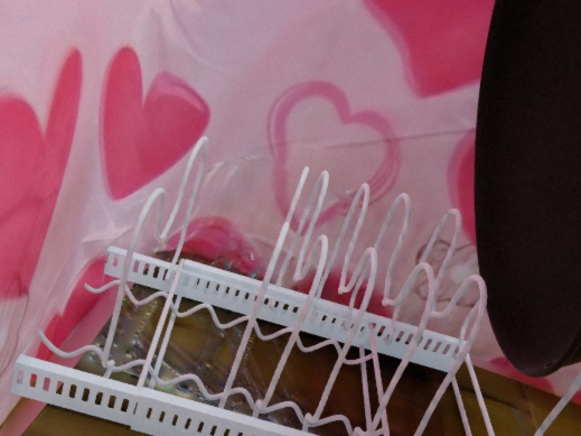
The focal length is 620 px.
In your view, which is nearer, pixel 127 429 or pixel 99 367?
pixel 127 429

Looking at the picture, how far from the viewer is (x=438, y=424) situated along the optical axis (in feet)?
1.903

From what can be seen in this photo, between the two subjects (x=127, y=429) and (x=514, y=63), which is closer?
(x=127, y=429)

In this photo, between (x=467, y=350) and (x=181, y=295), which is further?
(x=181, y=295)

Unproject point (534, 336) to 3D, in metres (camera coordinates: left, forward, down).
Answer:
(-0.169, 0.449, 0.083)

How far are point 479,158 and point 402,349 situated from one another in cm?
20.5

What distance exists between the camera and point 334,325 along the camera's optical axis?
0.621m

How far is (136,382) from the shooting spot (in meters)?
0.500

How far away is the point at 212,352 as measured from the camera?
0.558m

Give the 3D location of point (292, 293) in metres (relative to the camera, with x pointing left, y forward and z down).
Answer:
(-0.002, 0.607, 0.073)

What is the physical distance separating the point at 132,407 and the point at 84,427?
0.126ft

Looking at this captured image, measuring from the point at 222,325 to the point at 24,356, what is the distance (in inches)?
7.26

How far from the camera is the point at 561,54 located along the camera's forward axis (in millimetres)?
506

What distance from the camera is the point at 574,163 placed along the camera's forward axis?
1.688 ft

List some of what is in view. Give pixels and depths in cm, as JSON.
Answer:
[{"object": "white pot rack", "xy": [450, 359], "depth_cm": 63.9}]

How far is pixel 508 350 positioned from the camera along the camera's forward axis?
44.1 cm

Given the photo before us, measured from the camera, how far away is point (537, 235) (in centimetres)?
52.2

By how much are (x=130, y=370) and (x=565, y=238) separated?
365 millimetres
